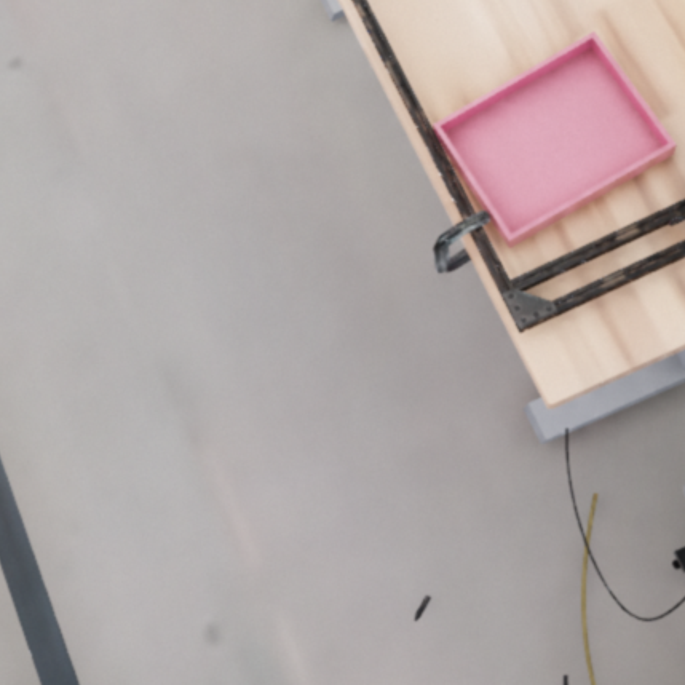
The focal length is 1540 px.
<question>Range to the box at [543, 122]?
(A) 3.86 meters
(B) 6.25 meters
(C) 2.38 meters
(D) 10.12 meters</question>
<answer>(C) 2.38 meters</answer>
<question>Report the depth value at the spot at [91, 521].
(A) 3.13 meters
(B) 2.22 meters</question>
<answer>(A) 3.13 meters</answer>
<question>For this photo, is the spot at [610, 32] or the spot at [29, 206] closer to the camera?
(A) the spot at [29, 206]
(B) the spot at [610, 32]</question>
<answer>(B) the spot at [610, 32]</answer>
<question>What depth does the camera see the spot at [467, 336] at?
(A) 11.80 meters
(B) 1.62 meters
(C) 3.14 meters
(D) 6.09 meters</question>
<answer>(C) 3.14 meters</answer>
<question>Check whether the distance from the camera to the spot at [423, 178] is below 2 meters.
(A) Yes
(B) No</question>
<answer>(B) No</answer>
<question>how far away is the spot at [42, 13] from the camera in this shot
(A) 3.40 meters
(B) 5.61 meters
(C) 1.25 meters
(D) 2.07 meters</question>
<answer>(A) 3.40 meters</answer>
